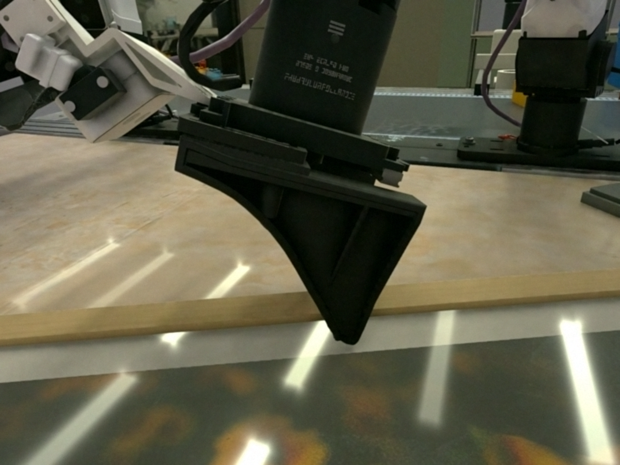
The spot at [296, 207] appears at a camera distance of 19.2 cm.
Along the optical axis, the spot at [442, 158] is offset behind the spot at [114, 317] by 30.7 cm.
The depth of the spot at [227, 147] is 16.4 cm.
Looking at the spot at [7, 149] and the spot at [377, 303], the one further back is the spot at [7, 149].
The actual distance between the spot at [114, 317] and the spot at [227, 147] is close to 13.3 cm.
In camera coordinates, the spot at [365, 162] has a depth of 18.3 cm.
